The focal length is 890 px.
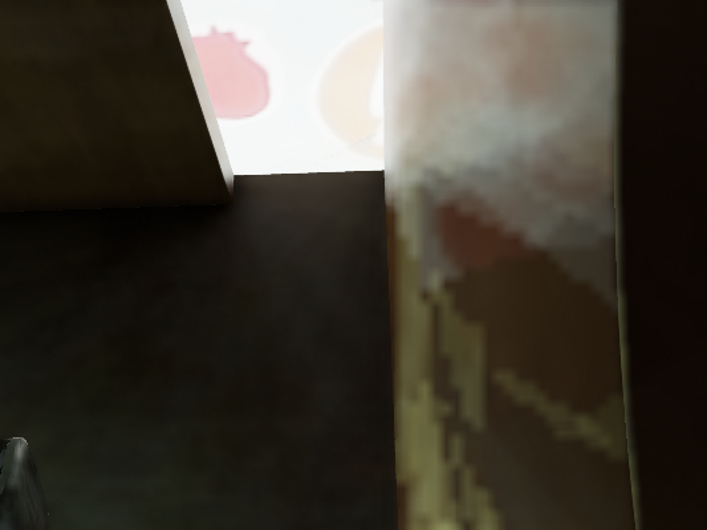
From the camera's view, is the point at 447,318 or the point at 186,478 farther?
the point at 186,478

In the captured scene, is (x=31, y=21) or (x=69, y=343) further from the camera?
(x=69, y=343)

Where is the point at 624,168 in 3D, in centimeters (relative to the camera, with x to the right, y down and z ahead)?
(1.9, -0.7, 6.3)

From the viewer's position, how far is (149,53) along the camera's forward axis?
0.818 ft

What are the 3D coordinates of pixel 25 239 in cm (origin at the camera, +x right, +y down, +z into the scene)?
(-12.1, -1.0, 32.6)

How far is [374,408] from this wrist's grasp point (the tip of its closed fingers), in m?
0.20

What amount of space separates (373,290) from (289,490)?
75 mm

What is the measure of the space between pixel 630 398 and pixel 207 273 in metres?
0.27

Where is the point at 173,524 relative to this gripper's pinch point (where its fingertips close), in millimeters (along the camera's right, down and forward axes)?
(-65, 58, 185)

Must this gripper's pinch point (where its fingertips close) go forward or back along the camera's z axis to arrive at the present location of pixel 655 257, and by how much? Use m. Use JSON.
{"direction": "back", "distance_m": 0.040}

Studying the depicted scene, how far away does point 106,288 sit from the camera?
0.32 m

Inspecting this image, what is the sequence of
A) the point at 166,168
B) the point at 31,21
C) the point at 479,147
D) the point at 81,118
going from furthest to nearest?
the point at 166,168 → the point at 81,118 → the point at 31,21 → the point at 479,147

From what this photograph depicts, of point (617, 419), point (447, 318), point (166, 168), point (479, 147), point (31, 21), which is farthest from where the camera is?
point (166, 168)

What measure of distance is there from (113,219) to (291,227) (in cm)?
6.7

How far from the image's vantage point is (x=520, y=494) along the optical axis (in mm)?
30

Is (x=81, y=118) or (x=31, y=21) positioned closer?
(x=31, y=21)

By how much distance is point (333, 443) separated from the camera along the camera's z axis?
0.29 metres

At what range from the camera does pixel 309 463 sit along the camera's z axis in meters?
0.29

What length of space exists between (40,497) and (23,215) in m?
0.25

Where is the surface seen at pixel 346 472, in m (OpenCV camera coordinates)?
(-0.002, 0.067, 0.285)

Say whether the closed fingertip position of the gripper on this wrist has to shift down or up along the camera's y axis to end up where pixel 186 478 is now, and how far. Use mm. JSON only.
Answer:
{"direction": "down", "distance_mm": 45}

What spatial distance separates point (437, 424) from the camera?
0.07 metres

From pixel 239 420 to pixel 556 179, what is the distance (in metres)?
0.28

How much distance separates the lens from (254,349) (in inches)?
11.98

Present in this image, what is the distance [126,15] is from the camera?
9.24 inches

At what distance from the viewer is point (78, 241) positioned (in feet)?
1.06

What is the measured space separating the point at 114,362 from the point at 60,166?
70mm
